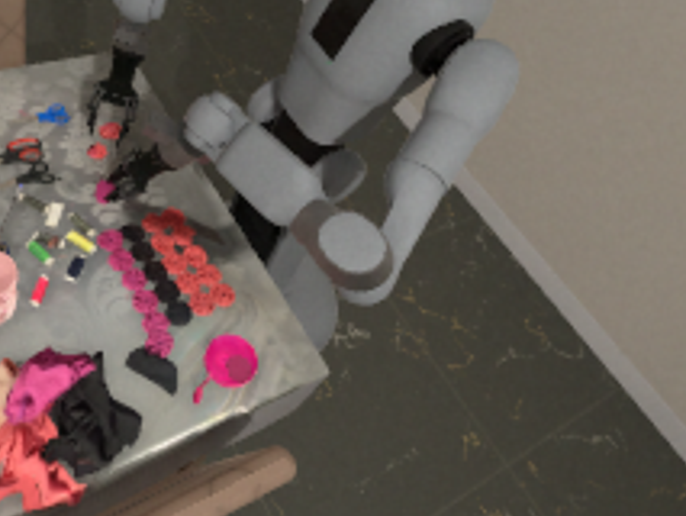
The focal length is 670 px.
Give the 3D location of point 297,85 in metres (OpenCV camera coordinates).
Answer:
(-0.087, -0.322, 1.243)

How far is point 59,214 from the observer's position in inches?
47.30

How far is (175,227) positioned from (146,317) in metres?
0.218

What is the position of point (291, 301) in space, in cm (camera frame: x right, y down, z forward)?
(-15.6, 12.6, 195.1)

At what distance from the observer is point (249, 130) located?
1.022m

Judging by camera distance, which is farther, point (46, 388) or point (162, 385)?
point (162, 385)

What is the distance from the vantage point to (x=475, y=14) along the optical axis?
1.082 meters

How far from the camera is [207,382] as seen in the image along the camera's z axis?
1.129m

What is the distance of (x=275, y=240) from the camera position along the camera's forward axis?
5.207 feet

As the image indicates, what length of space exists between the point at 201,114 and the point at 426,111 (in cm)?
34.7

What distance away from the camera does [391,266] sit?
0.926 metres

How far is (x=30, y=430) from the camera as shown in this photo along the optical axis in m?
0.938

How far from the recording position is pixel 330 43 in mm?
1128

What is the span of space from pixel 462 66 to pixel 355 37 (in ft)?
0.620

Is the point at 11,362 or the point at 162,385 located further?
the point at 162,385

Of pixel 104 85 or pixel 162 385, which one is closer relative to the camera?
pixel 162 385

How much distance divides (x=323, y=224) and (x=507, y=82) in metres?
0.339
